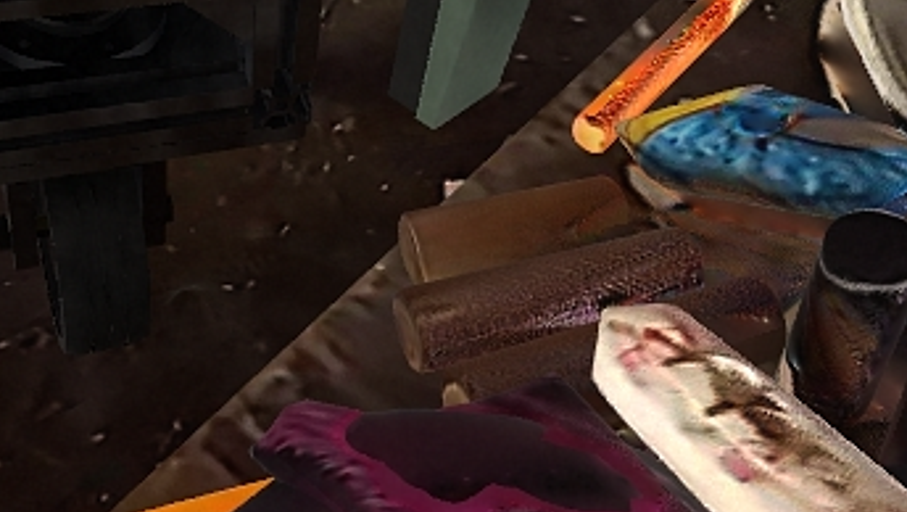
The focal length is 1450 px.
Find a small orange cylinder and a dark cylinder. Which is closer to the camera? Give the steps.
Small orange cylinder: pixel (649, 88), depth ≈ 47.8 cm
Dark cylinder: pixel (881, 259), depth ≈ 37.8 cm
Depths: 37.8 < 47.8
Closer: dark cylinder
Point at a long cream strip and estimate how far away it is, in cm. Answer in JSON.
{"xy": [655, 376], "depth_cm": 29.3}
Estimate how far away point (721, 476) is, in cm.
27.1
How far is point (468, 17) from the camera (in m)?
0.269
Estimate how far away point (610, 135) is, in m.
0.462
